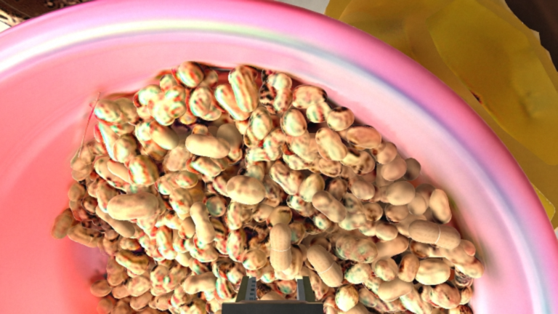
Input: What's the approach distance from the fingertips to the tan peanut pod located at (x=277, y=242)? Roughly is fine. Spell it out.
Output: one inch
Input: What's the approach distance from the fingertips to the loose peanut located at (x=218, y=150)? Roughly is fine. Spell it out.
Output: one inch
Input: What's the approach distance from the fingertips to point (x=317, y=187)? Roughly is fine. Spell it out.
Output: one inch
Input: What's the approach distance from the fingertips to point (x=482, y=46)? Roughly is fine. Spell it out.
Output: seven inches
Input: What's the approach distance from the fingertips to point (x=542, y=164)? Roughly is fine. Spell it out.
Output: eight inches
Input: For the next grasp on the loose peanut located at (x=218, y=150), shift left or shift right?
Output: left
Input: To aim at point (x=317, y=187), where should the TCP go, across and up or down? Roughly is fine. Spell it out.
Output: one inch to the right, two inches up
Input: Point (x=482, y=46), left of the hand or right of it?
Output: right
